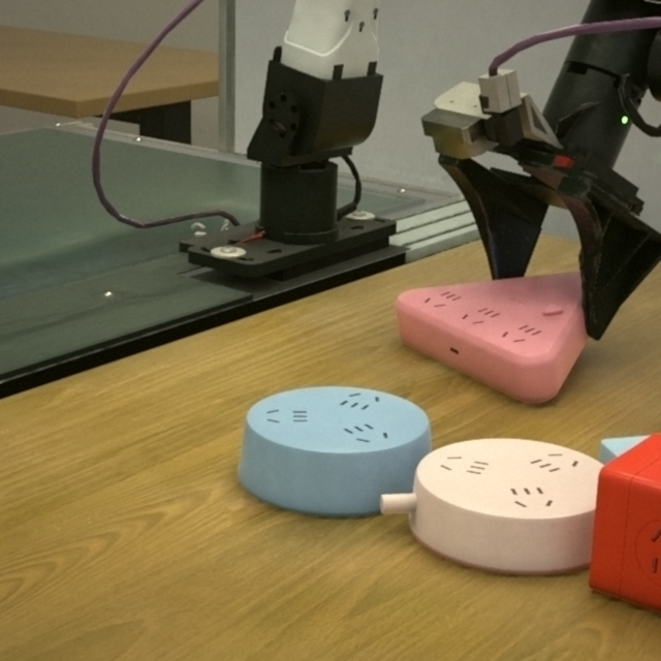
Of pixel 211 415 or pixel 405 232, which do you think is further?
pixel 405 232

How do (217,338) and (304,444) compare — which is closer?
(304,444)

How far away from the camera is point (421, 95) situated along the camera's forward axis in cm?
144.1

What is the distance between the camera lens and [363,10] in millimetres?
1098

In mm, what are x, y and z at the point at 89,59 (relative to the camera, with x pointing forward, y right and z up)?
(2710, -446, 501)

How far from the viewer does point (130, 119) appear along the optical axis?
258.6 centimetres

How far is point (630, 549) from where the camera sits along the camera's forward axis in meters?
0.646

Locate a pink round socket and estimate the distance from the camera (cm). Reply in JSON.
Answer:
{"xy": [466, 514], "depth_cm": 68.0}

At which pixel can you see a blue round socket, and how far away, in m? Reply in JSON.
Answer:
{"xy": [346, 434], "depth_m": 0.750}

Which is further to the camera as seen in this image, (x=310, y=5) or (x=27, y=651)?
(x=310, y=5)

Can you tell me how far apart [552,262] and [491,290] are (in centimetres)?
24.9

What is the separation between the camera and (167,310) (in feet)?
3.432

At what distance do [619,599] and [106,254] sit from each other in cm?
64.3

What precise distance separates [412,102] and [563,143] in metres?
0.537

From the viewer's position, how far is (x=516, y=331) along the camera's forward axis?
915mm

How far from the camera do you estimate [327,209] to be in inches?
45.93

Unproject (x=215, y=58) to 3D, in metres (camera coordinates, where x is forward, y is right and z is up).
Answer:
(2.767, -0.217, 0.514)

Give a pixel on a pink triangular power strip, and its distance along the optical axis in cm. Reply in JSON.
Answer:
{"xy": [505, 320], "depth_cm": 93.2}

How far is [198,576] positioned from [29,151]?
100.8 centimetres

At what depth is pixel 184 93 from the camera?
2441mm
